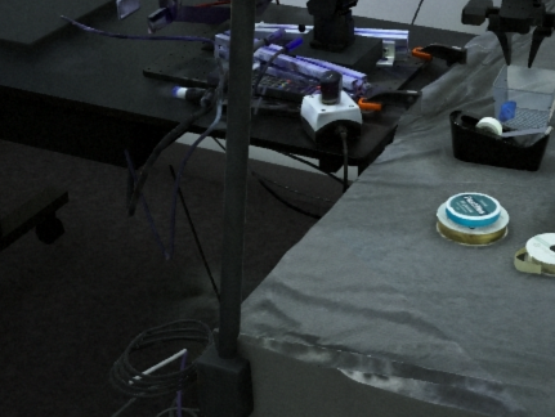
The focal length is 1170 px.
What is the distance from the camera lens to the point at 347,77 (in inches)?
78.11

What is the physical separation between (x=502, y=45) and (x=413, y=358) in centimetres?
69.4

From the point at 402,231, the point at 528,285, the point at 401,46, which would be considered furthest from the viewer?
the point at 401,46

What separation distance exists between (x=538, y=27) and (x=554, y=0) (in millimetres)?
672

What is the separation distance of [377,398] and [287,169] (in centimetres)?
188.1

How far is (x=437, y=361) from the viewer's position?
1379mm

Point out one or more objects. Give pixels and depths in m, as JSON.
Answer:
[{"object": "white spool", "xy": [551, 263], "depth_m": 1.525}, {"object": "emergency stop box", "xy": [326, 108], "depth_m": 1.875}]

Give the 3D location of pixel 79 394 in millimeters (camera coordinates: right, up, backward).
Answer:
(-420, -394, -2496)

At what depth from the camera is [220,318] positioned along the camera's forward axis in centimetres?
140.8

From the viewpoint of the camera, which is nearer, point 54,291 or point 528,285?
point 528,285

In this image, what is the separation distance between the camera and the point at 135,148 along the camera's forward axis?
2.215 meters

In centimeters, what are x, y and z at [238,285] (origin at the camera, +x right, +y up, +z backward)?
(-4.5, -9.0, -138.2)

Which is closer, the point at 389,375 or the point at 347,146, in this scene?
the point at 389,375

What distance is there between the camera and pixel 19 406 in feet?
8.091

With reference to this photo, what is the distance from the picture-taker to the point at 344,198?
173.1 centimetres

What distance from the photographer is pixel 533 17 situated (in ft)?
5.814

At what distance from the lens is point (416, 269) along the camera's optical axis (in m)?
1.556

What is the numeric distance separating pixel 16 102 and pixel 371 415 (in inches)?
47.50
